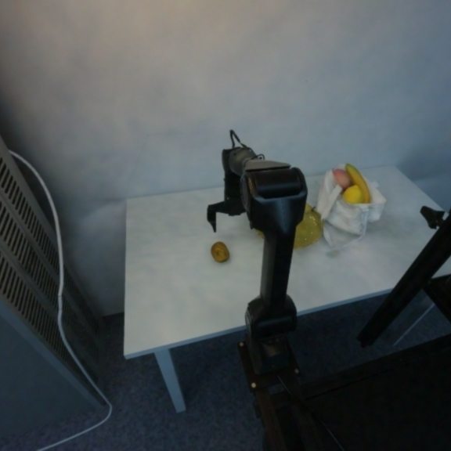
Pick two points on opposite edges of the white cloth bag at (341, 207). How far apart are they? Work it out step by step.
Real span ≈ 21.5 cm
Edges: (318, 196), (373, 222)
Apparent span = √((373 − 318)² + (222 − 196)²) = 61 px
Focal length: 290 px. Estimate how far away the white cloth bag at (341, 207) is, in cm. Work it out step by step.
Depth = focal length × real span / apparent span = 290 × 21.5 / 61 = 102.2 cm
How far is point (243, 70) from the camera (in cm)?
89.0
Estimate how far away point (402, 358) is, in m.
0.758
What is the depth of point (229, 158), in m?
0.654
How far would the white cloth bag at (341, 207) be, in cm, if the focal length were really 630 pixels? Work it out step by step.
Depth = focal length × real span / apparent span = 630 × 21.5 / 61 = 222.0 cm
